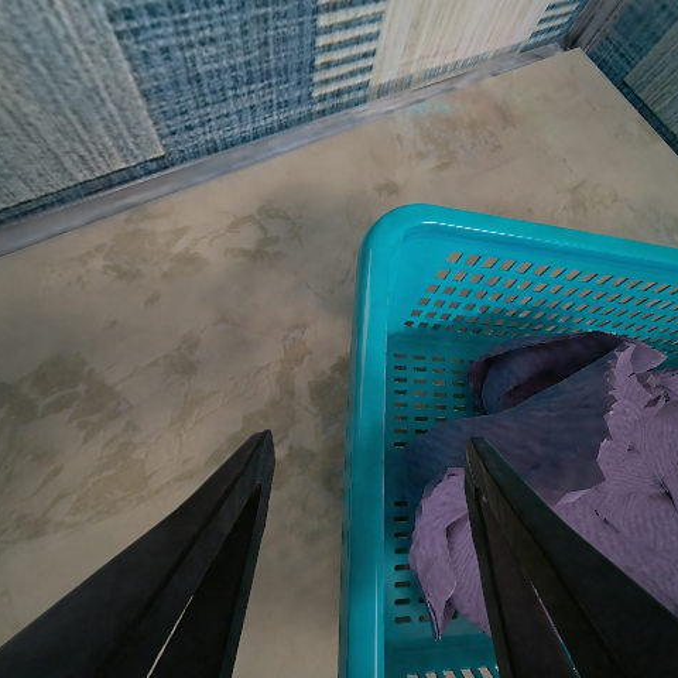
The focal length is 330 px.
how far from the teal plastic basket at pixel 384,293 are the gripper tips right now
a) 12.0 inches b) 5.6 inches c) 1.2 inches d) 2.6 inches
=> d
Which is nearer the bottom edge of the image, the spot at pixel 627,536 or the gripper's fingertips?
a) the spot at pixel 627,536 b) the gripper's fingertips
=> a
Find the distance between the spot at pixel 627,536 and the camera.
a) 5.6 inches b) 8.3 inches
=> b
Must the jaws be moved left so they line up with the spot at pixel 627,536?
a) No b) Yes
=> a
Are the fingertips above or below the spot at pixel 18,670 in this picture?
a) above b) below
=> a
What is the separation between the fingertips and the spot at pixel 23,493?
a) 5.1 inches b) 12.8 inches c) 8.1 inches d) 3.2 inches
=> c
